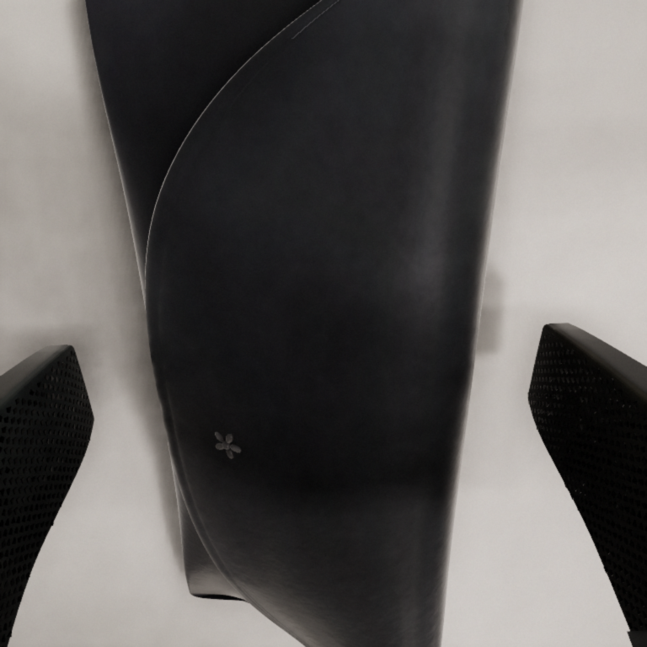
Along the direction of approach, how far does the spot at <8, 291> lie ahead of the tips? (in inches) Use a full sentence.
Depth-wise, along the approach, the spot at <8, 291> lies in front of the fingers by 0.6 in.

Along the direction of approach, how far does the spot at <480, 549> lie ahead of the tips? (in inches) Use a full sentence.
Depth-wise, along the approach, the spot at <480, 549> lies in front of the fingers by 0.4 in.

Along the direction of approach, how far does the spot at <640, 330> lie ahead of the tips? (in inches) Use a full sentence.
Depth-wise, along the approach, the spot at <640, 330> lies in front of the fingers by 0.6 in.

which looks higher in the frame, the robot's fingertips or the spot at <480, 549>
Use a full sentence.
The robot's fingertips are higher in the frame.

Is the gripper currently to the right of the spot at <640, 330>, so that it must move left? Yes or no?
no

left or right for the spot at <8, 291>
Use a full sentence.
To line up with the spot at <8, 291>, the gripper must shift left.

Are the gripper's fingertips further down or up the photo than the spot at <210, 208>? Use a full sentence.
In the photo, the gripper's fingertips appear further down.

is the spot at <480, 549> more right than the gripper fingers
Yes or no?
yes

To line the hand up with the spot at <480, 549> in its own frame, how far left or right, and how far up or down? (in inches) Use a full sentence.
The in-plane displacement from the gripper axis to the spot at <480, 549> amounts to 2.0 in to the right and 3.0 in down.

